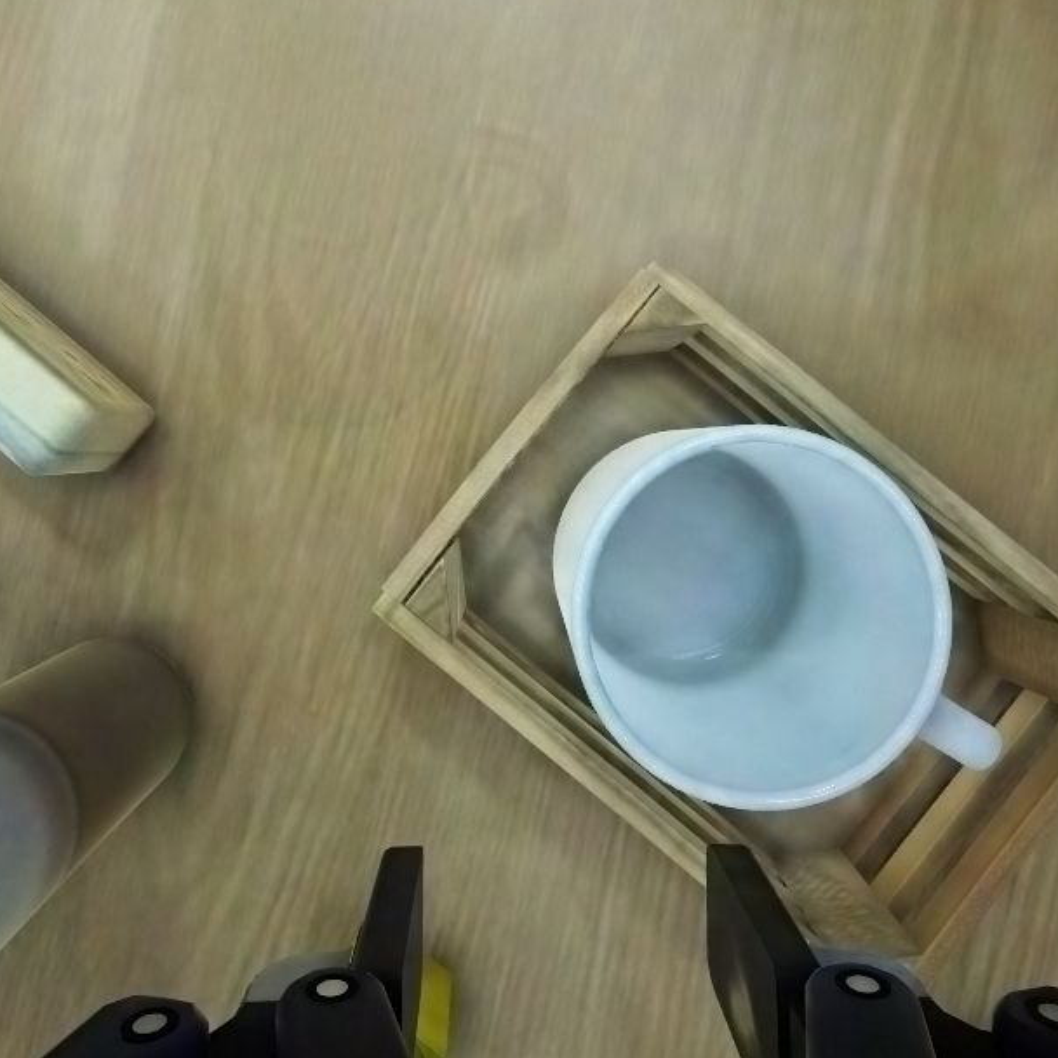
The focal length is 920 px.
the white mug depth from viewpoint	27.0 cm.
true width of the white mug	7.7 cm.
